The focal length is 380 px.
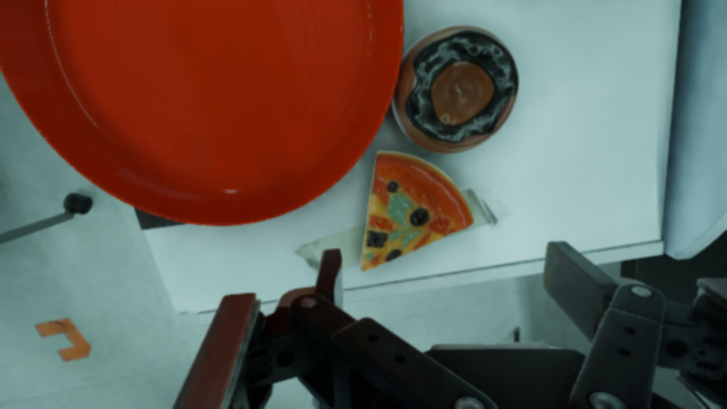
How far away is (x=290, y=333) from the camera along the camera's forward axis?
0.107 m

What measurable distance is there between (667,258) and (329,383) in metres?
0.375

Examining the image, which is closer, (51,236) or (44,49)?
(44,49)

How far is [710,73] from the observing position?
0.606 ft

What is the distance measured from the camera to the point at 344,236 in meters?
0.220

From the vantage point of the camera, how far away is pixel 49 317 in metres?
1.188

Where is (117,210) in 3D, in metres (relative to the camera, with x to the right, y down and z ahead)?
(-0.705, 0.018, 1.078)

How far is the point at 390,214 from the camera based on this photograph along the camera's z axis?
0.654ft

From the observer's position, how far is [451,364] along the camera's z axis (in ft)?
0.293

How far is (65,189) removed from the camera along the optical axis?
1056 millimetres

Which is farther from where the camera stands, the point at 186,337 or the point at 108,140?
the point at 186,337

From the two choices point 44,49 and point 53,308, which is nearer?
point 44,49

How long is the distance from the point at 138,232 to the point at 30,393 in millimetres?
761

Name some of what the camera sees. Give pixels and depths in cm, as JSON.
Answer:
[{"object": "orange pizza slice toy", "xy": [412, 201], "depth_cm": 19.8}, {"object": "brown round donut toy", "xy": [442, 97], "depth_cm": 17.4}]

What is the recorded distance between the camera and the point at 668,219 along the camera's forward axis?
22.0 cm

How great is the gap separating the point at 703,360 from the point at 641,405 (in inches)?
2.27

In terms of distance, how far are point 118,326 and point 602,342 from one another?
1.440 m

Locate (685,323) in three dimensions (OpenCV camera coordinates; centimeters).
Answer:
(9.0, 3.3, 10.5)
